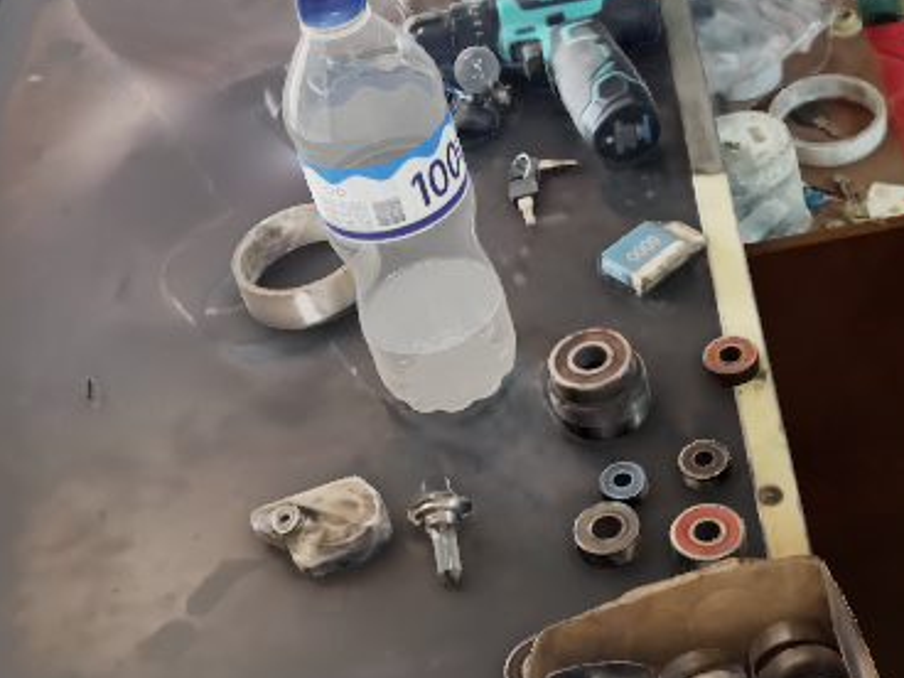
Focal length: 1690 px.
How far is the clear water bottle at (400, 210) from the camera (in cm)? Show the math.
True size: about 8.1 cm
Edges: (324, 233), (473, 189)
Size in pixels = sqrt((473 - 324)^2 + (233 - 189)^2) = 155 px
Depth = focal length * true size / size in pixels = 1690 * 8.1 / 155 = 88.3 cm
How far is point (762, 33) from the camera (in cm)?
133.1
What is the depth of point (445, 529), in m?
0.86
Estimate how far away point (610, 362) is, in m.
0.90
